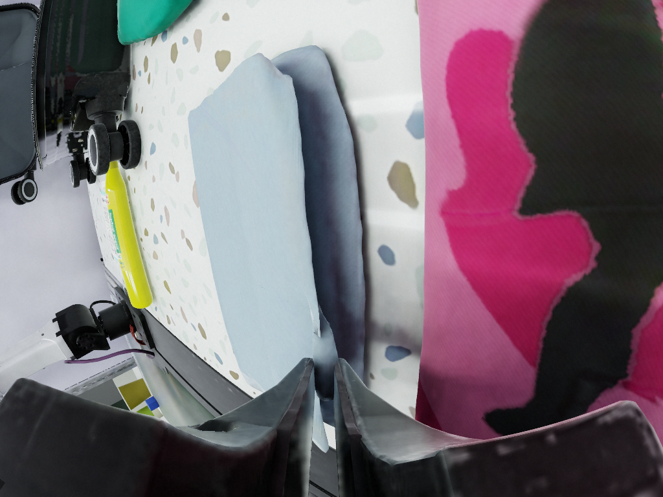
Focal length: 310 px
### Using depth, how far is the blue grey folded cloth at pixel (255, 183) from the spot at (228, 94)? Give it in inches. Number only.
2.1

### Now find how far the spot at (106, 34) is from the yellow bottle at pixel (120, 221). Give it in inches. Number only.
8.9

### Estimate how far the spot at (416, 81) lies from the spot at (366, 187) in the physical scene. Give it in inches. Number only.
1.9

### Need depth of the blue grey folded cloth at pixel (255, 183) from the camera. Give it in inches. Number only.
5.0

### Tell me the distance between the spot at (73, 58) and the spot at (98, 143). Give it in inches. Number only.
4.0

### depth from camera for the yellow bottle at pixel (120, 221)
Give it in inches. Number only.
12.7

### What's the z-distance of the spot at (366, 187) from the camera? Give it in inches. Number only.
4.9

